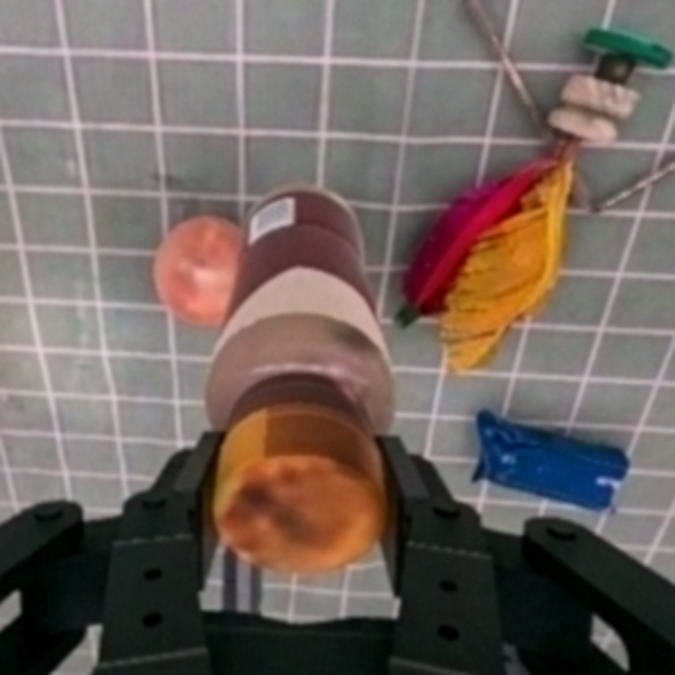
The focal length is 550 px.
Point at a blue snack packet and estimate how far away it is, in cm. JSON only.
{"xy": [588, 486], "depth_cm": 37.5}
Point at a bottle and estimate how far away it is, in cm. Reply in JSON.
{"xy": [312, 330], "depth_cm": 14.4}
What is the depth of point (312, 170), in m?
0.323
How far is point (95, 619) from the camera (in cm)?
10.0
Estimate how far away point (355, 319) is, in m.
0.156
